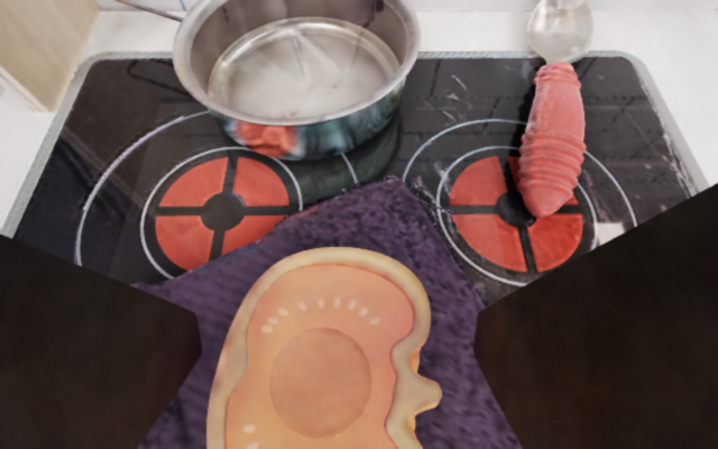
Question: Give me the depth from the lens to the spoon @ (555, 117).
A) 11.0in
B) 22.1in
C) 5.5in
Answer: C)

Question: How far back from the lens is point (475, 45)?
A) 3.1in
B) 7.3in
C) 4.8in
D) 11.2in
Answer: B)

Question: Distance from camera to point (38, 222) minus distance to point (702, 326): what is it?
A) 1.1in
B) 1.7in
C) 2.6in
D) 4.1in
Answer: D)

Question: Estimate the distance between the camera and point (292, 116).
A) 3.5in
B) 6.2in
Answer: B)

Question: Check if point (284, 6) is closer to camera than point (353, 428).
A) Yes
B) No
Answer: B)

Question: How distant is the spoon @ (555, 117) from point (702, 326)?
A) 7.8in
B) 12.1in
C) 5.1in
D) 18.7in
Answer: C)

